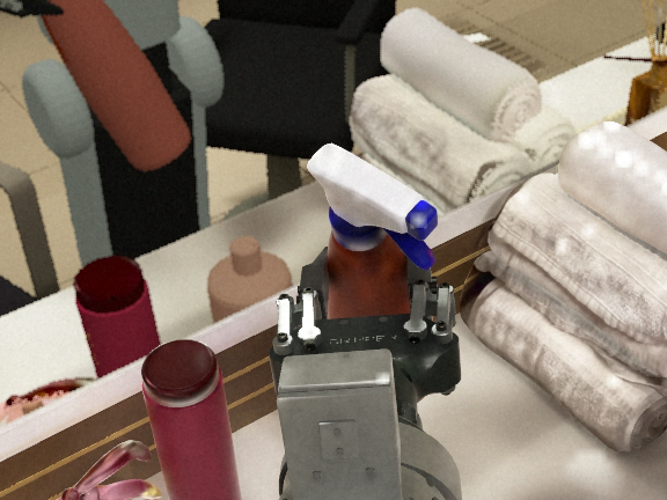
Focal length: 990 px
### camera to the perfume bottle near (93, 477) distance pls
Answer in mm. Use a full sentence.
Looking through the camera, the perfume bottle near (93, 477) is about 784 millimeters away.

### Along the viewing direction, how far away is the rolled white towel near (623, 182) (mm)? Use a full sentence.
The estimated depth of the rolled white towel near (623, 182) from the camera is 891 millimeters.

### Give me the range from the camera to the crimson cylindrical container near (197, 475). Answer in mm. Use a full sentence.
The z-distance from the camera to the crimson cylindrical container near (197, 475) is 804 millimeters.

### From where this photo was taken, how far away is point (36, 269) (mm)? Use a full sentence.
Point (36, 269) has a depth from the camera of 723 millimeters.

